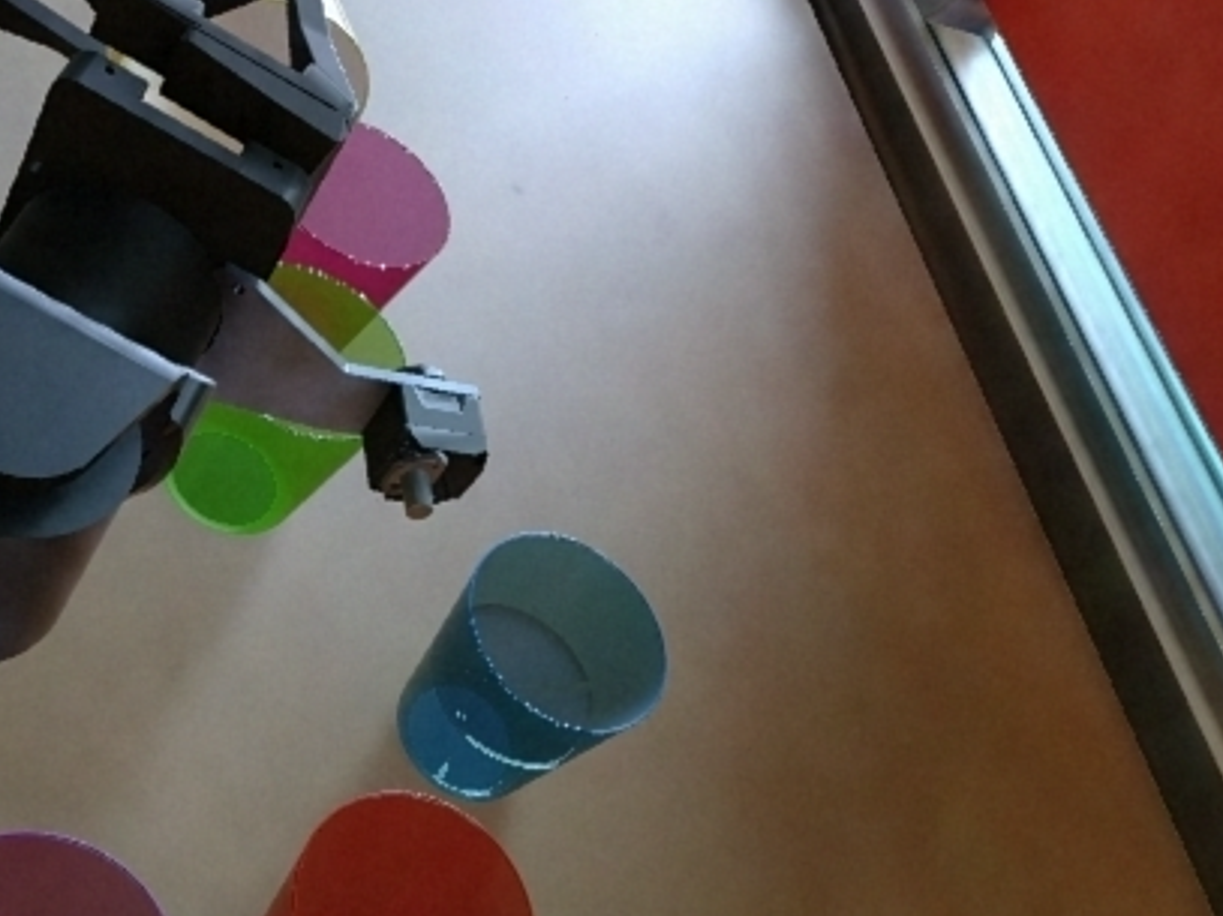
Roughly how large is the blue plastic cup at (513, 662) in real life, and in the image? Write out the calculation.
Physical size ~ 10.1 cm
Endpoints: (396, 729), (641, 591)
Apparent size = sqrt((641 - 396)**2 + (729 - 591)**2) = 281 px
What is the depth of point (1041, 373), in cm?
92.0
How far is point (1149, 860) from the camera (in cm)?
78.2
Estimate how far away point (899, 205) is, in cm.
104.9
